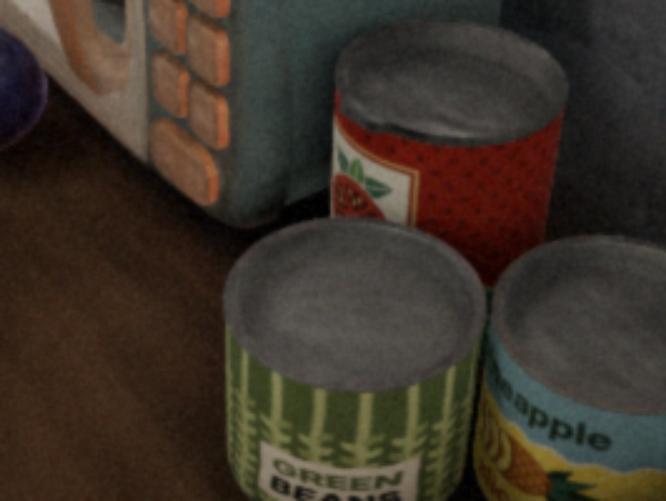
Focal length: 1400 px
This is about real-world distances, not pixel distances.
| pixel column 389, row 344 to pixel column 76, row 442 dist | 90 millimetres. |
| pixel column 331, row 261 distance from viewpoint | 364 millimetres. |
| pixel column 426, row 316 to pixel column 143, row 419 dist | 84 millimetres. |
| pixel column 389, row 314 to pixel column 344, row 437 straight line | 37 millimetres. |
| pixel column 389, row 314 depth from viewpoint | 349 millimetres. |
